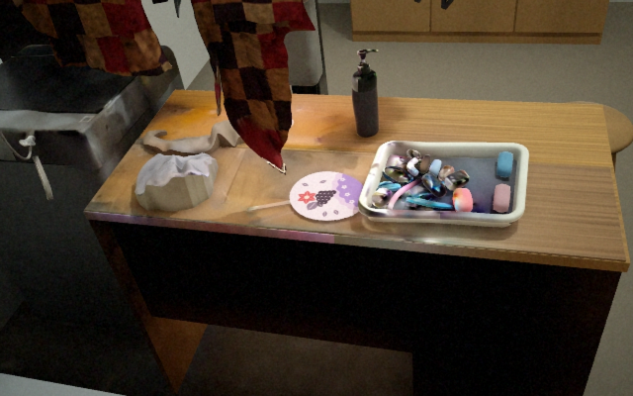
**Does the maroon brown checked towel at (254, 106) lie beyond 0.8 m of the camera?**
yes

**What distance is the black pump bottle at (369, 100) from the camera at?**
1.49 m

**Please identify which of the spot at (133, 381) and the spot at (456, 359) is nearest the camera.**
the spot at (456, 359)

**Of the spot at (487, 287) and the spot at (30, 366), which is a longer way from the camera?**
the spot at (30, 366)

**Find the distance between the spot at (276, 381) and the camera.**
1.97 m

